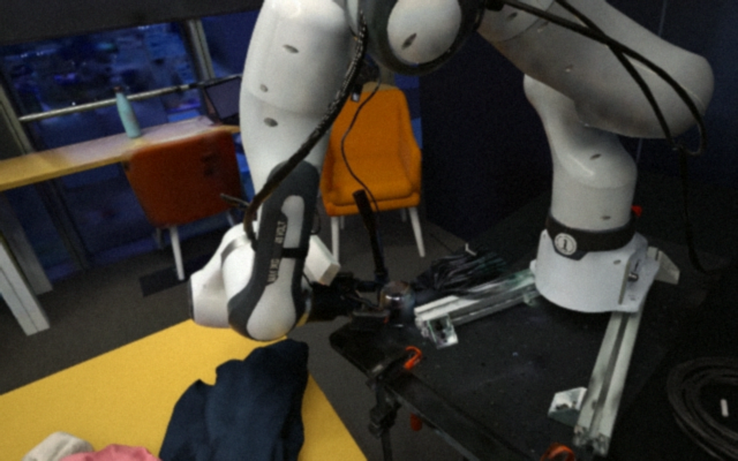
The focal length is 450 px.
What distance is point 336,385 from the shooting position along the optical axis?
172.0cm

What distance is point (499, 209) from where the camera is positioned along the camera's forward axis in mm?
2199

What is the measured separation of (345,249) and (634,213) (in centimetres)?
196.8

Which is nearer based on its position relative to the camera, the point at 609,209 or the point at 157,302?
the point at 609,209

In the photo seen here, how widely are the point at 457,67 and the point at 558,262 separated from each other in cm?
161.4

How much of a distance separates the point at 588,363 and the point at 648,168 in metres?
1.111

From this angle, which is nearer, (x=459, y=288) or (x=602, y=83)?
(x=602, y=83)

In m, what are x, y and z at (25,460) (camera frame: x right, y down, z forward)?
(-0.506, 0.340, 0.669)

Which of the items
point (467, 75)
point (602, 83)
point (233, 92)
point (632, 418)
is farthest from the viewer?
point (233, 92)

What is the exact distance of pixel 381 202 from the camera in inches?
88.16

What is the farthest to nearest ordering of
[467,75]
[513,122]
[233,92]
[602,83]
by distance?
[233,92] → [467,75] → [513,122] → [602,83]

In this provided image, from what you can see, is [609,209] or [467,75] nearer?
[609,209]

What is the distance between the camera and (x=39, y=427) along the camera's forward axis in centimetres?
76.3

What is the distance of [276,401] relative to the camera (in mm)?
676

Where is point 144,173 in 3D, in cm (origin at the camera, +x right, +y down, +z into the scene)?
(-102.9, -26.2, 207.7)

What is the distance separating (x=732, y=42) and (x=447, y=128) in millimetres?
1236

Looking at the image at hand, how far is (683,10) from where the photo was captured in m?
1.288

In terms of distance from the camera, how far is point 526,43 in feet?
1.627

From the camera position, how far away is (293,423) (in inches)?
27.41

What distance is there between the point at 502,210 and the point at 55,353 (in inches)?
85.46

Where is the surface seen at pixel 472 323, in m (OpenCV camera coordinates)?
(0.182, 0.164, 0.799)

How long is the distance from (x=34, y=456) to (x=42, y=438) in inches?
3.43

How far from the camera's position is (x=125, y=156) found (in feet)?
6.592
